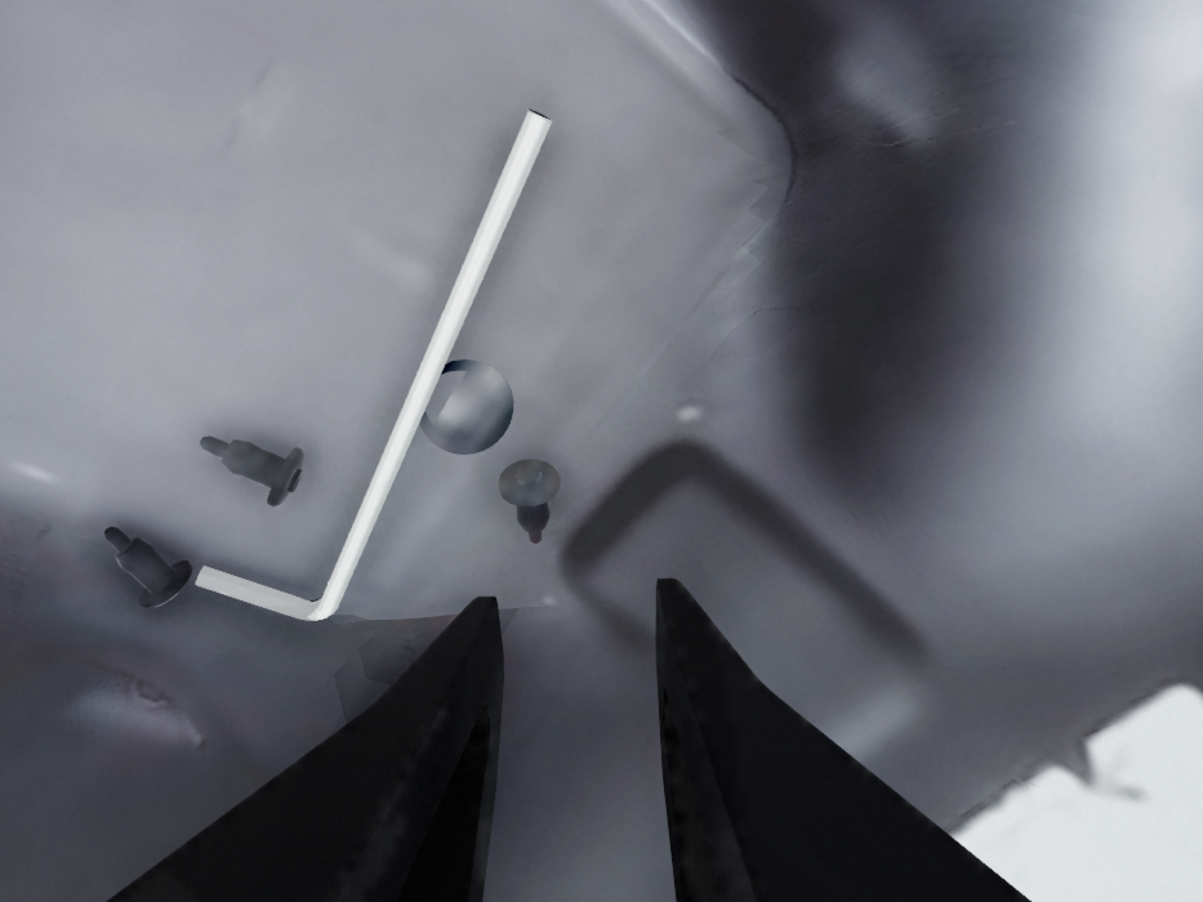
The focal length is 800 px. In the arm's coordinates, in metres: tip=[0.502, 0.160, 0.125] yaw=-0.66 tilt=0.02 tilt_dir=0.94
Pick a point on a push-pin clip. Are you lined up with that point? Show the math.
Push-pin clip: pixel (528, 476)
Spot straight below the gripper: (583, 477)
Error right in the picture ~ -0.010 m
Error up in the picture ~ 0.003 m
Picture right, in the arm's axes = (cos(yaw), sin(yaw)) = (cos(-0.66), sin(-0.66)) = (0.790, -0.613)
Picture up, in the arm's axes = (-sin(yaw), cos(yaw)) = (0.613, 0.790)
Move = error right * picture right + error up * picture up = -0.010 * (0.790, -0.613) + 0.003 * (0.613, 0.790) = (-0.006, 0.009) m
New position = tip + move = (0.502, 0.160) + (-0.006, 0.009) = (0.496, 0.169) m
Distance to move = sqrt((-0.006)**2 + 0.009**2) = 0.011 m
Lined up (within 0.02 m)? 0.011 < 0.02, so yes
